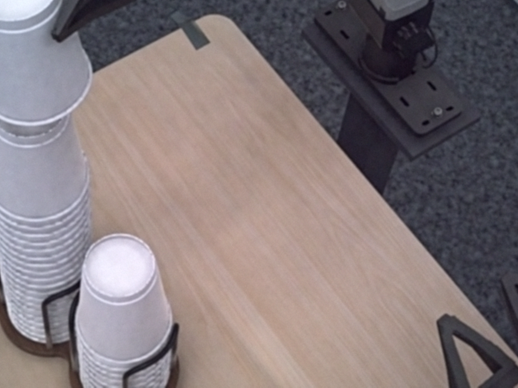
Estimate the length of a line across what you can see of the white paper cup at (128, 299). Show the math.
True size ≈ 8.1 cm
Opposite edges: (79, 299), (167, 299)
Size in the image = 167 − 79 = 88 px
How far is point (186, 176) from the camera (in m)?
1.38
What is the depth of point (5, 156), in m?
0.97
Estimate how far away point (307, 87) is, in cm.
232.8
